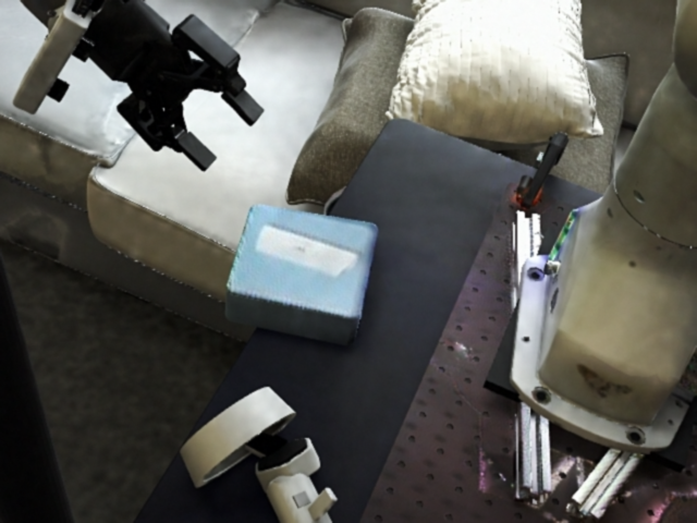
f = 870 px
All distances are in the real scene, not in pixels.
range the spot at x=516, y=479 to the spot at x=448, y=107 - 57.9 centimeters.
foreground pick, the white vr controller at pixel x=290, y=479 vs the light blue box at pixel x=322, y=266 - The white vr controller.
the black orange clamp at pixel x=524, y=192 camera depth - 90.6 centimeters.
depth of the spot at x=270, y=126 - 145.9 centimeters.
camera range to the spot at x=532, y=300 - 77.9 centimeters.
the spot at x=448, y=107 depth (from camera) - 113.1 centimeters.
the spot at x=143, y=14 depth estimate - 76.8 centimeters.
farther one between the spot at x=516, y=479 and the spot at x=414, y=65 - The spot at x=414, y=65.
